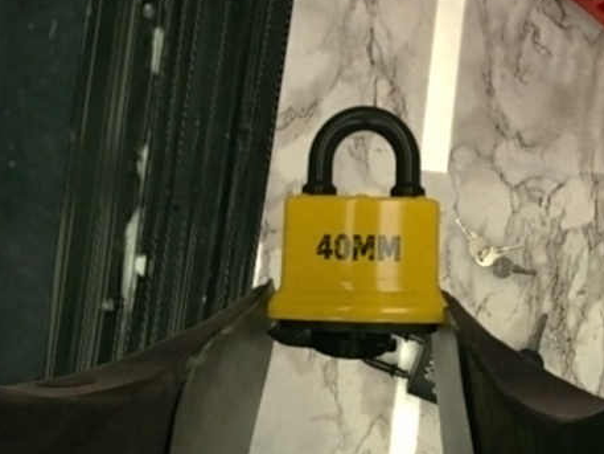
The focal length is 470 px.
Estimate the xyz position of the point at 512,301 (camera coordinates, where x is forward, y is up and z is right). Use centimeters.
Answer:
(37.7, -6.2, 18.1)

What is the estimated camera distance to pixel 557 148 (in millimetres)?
365

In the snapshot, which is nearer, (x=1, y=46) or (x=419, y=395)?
(x=419, y=395)

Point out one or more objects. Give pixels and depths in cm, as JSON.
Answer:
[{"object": "yellow padlock", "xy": [329, 242], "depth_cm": 12.8}, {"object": "silver keys", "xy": [483, 246], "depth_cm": 37.4}]

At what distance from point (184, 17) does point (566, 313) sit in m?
0.398

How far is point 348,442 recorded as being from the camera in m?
0.403

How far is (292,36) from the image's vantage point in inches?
15.36

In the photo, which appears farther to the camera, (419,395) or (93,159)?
(93,159)

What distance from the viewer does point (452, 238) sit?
38.1 centimetres

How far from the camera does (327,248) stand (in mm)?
128

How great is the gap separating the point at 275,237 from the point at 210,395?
0.301m

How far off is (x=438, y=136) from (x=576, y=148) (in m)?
0.118

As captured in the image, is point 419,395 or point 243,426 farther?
point 419,395

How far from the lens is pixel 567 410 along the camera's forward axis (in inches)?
2.26

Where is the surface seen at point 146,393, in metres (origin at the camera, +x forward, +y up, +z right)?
(0.079, -0.026, -0.023)

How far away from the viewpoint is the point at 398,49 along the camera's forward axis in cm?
37.9

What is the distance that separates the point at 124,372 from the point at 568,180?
383 mm

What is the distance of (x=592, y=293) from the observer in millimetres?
367
